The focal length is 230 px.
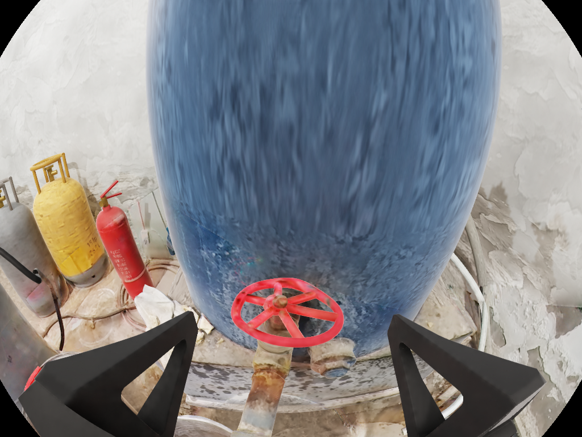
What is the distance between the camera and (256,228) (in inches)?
7.66

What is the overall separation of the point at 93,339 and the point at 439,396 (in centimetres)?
135.9

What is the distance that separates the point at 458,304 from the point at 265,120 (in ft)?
3.008

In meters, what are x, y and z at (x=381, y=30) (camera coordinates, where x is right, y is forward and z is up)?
(0.058, 0.104, 0.120)

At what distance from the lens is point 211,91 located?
5.80 inches

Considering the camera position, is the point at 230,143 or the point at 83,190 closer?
the point at 230,143

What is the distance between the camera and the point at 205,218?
0.215 metres

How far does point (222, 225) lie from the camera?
0.207m

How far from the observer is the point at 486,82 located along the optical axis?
0.129 m

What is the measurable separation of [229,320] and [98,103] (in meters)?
1.107

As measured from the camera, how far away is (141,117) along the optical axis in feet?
2.494

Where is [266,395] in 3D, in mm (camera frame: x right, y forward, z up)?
(-18, 138, -135)

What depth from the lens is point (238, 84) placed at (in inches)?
5.44

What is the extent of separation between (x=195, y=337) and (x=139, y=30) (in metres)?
1.114

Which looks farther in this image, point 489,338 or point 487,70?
point 489,338

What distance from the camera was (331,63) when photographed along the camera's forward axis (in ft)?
0.393

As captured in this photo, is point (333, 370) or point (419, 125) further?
point (333, 370)

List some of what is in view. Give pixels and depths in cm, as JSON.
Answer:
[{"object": "white hose", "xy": [473, 287], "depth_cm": 39.1}, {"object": "red valve wheel", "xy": [240, 299], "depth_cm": 15.3}, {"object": "red cylinder", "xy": [123, 243], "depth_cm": 74.1}, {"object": "black tube", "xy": [38, 280], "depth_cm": 27.0}]
